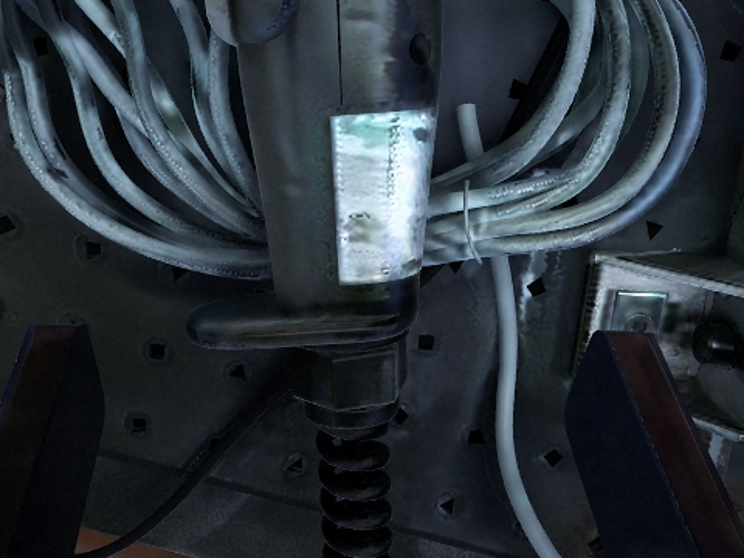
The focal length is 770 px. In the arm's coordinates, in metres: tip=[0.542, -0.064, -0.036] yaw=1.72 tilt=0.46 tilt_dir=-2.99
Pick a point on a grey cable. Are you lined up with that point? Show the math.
Grey cable: at (600, 106)
Spot straight below the gripper: (325, 247)
Gap right in the image ≈ 0.070 m
Gap up in the image ≈ 0.028 m
Image right, in the arm's axes = (cos(yaw), sin(yaw)) = (cos(1.72), sin(1.72)) = (-0.149, 0.989)
Image up, in the arm's axes = (-sin(yaw), cos(yaw)) = (-0.989, -0.149)
Move = gap right · image right + gap up · image up = 0.070 · (-0.149, 0.989) + 0.028 · (-0.989, -0.149) = (-0.038, 0.065) m
Target = tip + move = (0.542, -0.064) + (-0.038, 0.065) = (0.504, 0.001) m
Length of the move = √((-0.038)² + 0.065²) = 0.075 m
Lined up (within 0.02 m)? 0.075 ≥ 0.02, so no
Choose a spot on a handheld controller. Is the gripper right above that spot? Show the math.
Handheld controller: at (310, 151)
Spot straight below the gripper: (325, 247)
Gap right in the image ≈ -0.003 m
Gap up in the image ≈ 0.022 m
Image right, in the arm's axes = (cos(yaw), sin(yaw)) = (cos(1.72), sin(1.72)) = (-0.149, 0.989)
Image up, in the arm's axes = (-sin(yaw), cos(yaw)) = (-0.989, -0.149)
Move = gap right · image right + gap up · image up = -0.003 · (-0.149, 0.989) + 0.022 · (-0.989, -0.149) = (-0.021, -0.006) m
Target = tip + move = (0.542, -0.064) + (-0.021, -0.006) = (0.521, -0.070) m
Length of the move = √((-0.021)² + (-0.006)²) = 0.022 m
Lined up (within 0.02 m)? 0.022 ≥ 0.02, so no
